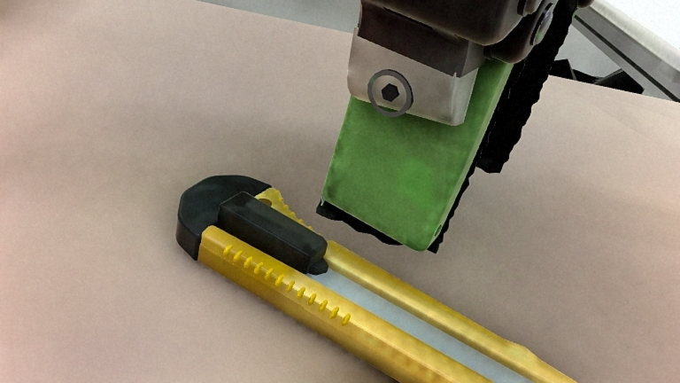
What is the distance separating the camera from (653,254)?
0.753 ft

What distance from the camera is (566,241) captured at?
0.223 meters

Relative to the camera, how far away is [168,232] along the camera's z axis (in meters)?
0.176

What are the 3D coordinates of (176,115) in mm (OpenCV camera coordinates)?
(-68, -32, 237)

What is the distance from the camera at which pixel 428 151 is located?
0.302 ft

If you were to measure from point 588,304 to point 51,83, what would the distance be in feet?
0.739

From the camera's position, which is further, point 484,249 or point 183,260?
point 484,249

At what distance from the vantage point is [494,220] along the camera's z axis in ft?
0.736

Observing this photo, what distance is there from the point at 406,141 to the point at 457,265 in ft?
0.364

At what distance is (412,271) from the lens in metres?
0.187

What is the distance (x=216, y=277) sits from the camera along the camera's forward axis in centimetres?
16.5

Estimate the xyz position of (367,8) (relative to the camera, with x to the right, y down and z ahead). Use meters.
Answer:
(0.004, -0.024, 0.074)

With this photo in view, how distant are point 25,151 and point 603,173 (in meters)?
0.256

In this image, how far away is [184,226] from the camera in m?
0.165

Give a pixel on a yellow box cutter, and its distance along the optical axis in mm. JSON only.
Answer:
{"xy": [300, 286], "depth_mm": 153}

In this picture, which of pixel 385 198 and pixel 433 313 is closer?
pixel 385 198

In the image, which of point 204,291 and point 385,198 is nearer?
point 385,198

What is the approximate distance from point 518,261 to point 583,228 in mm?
48
